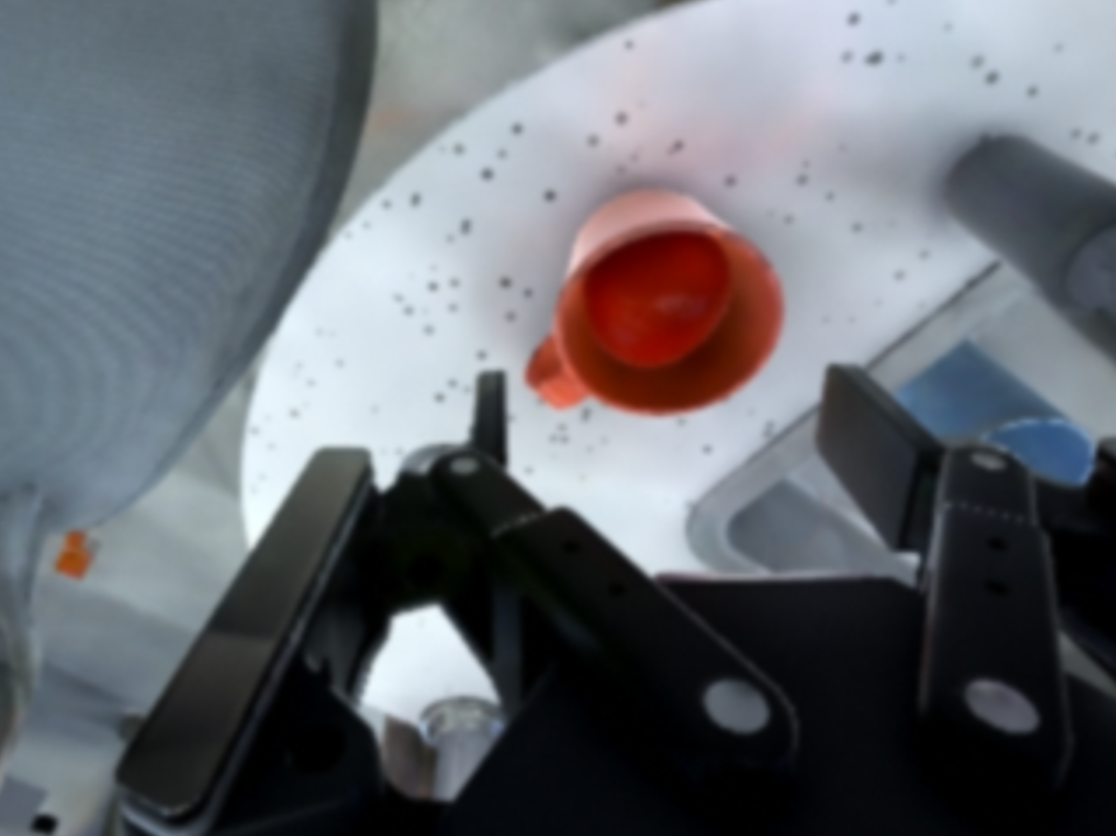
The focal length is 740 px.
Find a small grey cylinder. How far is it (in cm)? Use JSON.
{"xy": [1072, 232], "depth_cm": 16.2}
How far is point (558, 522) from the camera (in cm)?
9.8
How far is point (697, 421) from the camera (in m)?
0.258
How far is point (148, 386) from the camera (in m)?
0.389
